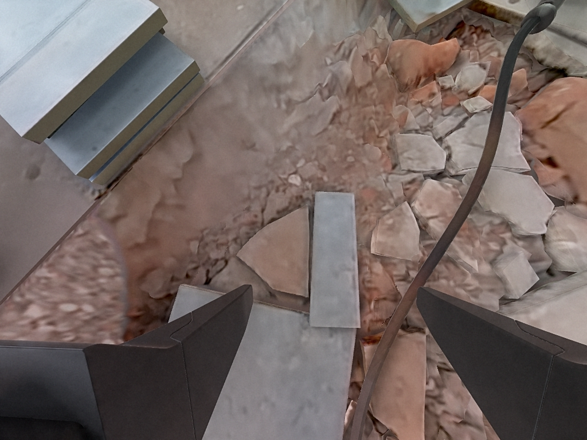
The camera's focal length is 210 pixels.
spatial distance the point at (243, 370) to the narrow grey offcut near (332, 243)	10.5 centimetres
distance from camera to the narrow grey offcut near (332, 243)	15.0 centimetres
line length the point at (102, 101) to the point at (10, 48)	4.9 centimetres
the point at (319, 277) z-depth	14.5 centimetres
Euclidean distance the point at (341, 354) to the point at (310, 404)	3.6 centimetres
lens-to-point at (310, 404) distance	13.3 centimetres
